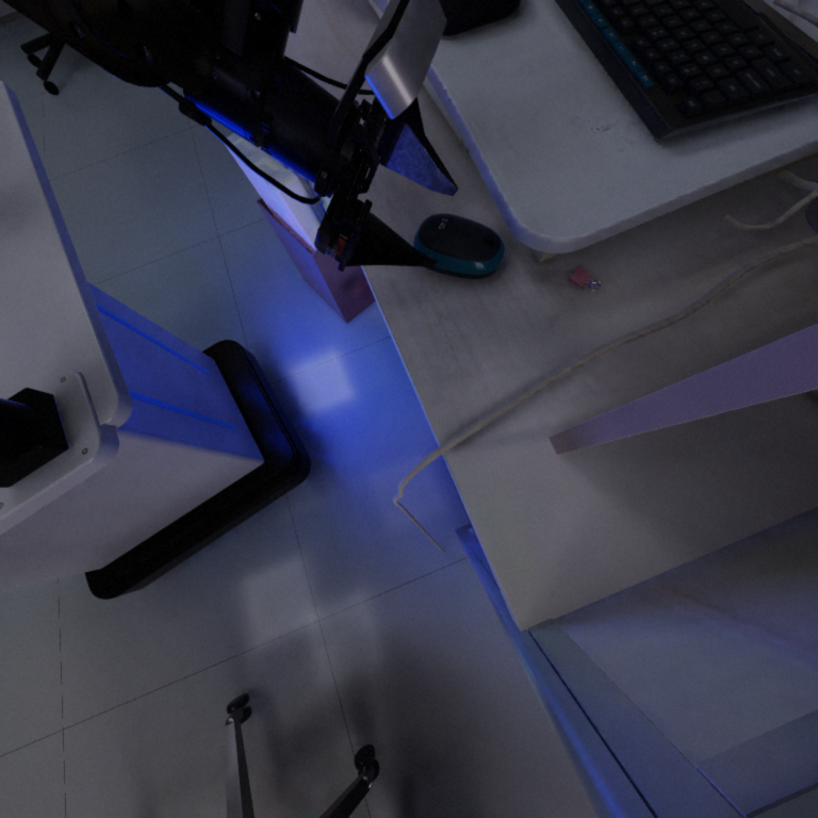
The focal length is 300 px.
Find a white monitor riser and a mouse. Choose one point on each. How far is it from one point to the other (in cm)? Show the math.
White monitor riser: pixel (555, 112), depth ≈ 29.3 cm
Mouse: pixel (454, 255), depth ≈ 29.2 cm
Offset in the image plane ≈ 17.0 cm
Depth offset = 29.3 − 29.2 = 0.1 cm
Straight-line distance = √(offset in the image plane² + depth offset²) = √(17.0² + 0.1²) = 17.0 cm
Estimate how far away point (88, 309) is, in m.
0.33
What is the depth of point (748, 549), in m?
0.21
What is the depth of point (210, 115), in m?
0.22
